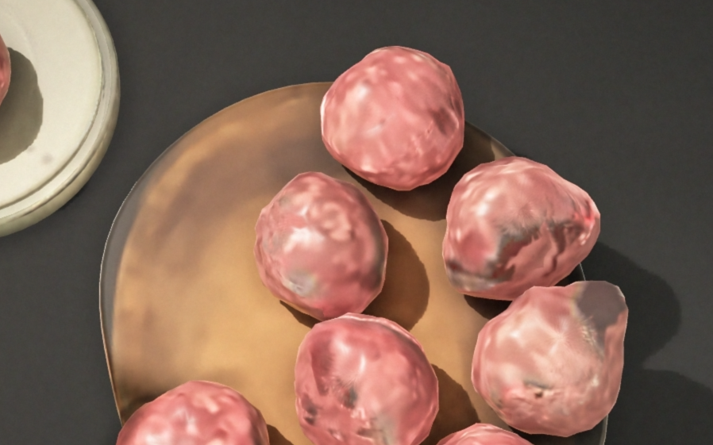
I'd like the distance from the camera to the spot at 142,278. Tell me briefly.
It's 0.943 m away.

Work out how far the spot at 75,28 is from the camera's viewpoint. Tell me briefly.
0.988 m, roughly.

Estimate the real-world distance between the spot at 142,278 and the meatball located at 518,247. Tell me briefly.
The distance is about 0.177 m.

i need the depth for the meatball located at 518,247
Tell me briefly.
0.897 m, roughly.

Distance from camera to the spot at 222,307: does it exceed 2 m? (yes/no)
no

